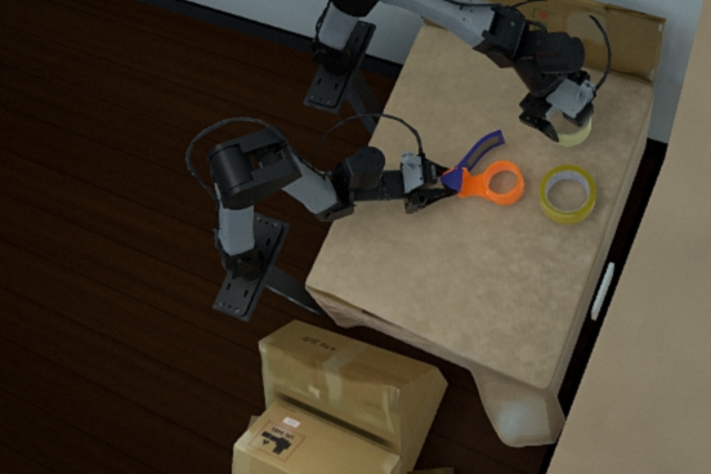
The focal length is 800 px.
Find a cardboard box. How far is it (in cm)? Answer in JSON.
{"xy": [376, 380], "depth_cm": 162.1}
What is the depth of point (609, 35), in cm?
144.3
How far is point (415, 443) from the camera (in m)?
1.799
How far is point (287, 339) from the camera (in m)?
1.744
